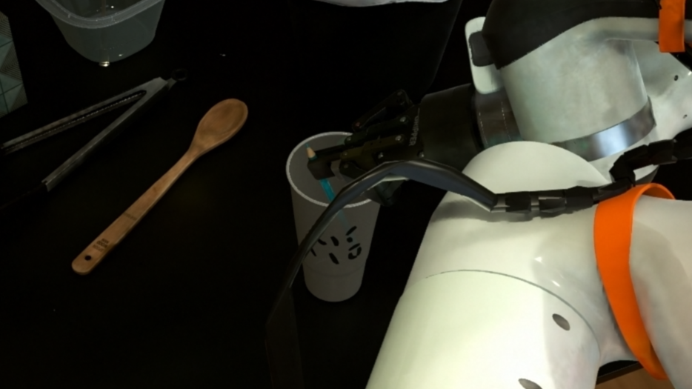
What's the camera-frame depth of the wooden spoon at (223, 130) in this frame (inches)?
Maybe 48.9 in.

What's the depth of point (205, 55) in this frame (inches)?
Maybe 52.8 in.

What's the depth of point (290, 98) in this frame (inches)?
Maybe 50.9 in.

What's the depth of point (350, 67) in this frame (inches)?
Maybe 48.0 in.

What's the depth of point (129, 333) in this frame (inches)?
Maybe 41.4 in.

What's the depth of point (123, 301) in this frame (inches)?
Maybe 42.5 in.

